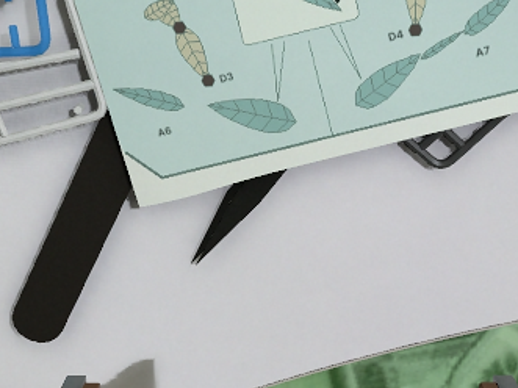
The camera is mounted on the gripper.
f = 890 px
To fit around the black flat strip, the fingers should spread two centimetres.
